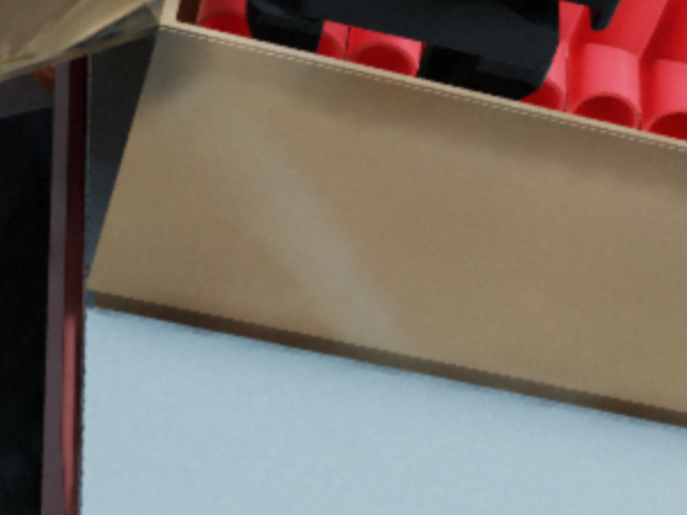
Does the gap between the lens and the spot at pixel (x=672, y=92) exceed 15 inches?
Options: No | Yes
Yes
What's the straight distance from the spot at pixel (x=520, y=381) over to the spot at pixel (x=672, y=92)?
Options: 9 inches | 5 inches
5 inches
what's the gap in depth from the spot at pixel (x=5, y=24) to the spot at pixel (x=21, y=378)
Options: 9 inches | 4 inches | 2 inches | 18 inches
18 inches
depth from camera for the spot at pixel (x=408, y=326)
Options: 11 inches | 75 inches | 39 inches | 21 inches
21 inches
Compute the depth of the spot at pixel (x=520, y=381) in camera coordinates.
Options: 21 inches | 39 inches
21 inches
